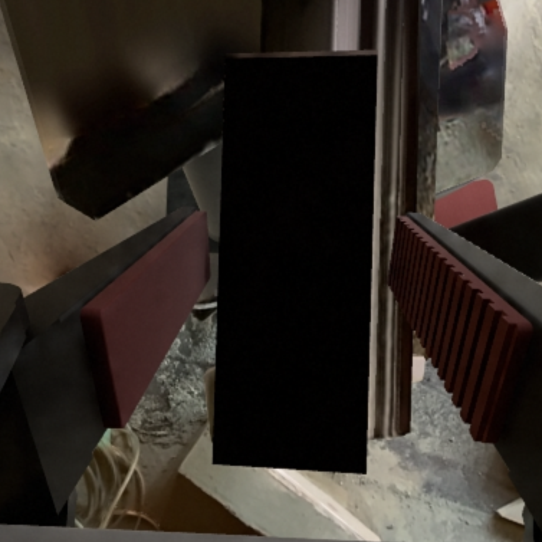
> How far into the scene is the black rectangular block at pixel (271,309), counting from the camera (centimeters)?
11.5cm.
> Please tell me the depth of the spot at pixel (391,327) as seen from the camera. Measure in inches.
5.4in.
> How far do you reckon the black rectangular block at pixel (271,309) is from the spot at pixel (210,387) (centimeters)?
3.1cm.
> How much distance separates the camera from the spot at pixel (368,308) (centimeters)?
11.2cm.
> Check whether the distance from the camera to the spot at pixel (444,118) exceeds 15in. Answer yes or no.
No.
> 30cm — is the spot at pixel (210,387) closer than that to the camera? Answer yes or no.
Yes.
